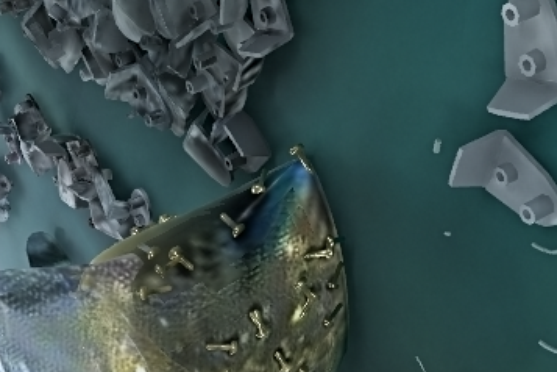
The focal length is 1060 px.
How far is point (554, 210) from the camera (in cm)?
25.0
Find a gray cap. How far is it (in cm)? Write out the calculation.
Position in the image: (150, 103)
Edges: (109, 72), (171, 113)
Size in the image = sqrt((171 - 109)^2 + (113 - 72)^2) = 74 px
Actual size ≈ 2.7 cm
Depth = focal length * actual size / size in the image = 1060 * 2.7 / 74 = 38.7 cm
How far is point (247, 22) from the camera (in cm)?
32.8
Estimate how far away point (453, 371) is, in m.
0.324
